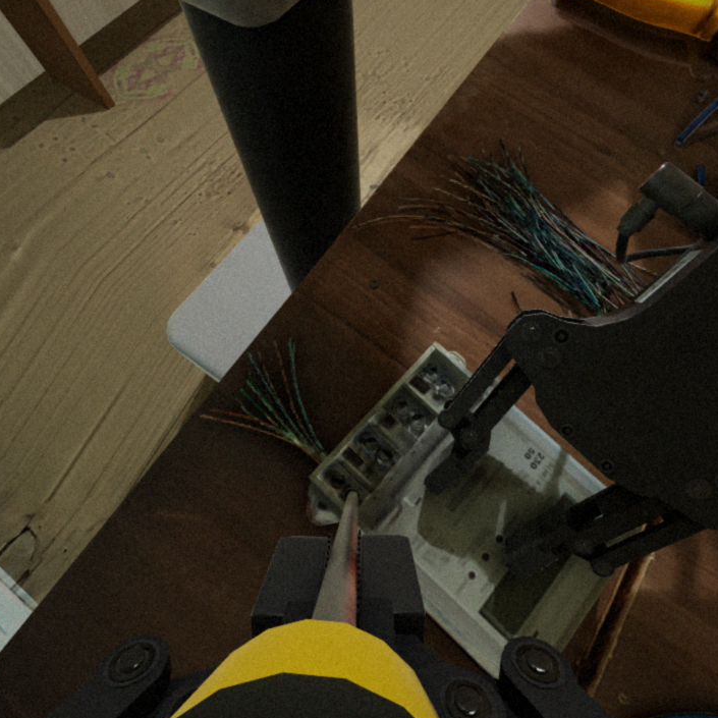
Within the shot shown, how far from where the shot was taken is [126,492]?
1049 millimetres

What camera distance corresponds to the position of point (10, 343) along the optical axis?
118.8cm

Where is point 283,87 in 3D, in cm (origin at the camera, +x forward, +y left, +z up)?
(30.9, 5.8, 21.1)

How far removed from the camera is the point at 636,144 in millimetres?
291

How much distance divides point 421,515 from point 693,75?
15.96 inches

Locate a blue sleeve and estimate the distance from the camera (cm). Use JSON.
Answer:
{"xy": [689, 127], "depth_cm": 29.0}

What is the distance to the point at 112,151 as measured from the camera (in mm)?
1347

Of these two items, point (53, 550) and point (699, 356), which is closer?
point (699, 356)

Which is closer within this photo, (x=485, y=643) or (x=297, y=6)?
(x=485, y=643)

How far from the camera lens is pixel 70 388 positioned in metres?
1.13

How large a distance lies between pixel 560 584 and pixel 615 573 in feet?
0.26

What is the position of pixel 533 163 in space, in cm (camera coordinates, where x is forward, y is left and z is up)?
(28.0, -12.4, 13.9)

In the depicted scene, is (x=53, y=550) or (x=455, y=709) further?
(x=53, y=550)

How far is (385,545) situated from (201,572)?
0.18 metres

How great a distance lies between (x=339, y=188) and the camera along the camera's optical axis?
1.404 feet

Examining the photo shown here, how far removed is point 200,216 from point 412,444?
1268mm

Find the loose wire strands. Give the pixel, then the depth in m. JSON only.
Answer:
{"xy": [293, 437], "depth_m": 0.210}

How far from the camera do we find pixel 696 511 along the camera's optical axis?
120mm

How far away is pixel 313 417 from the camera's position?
226 millimetres
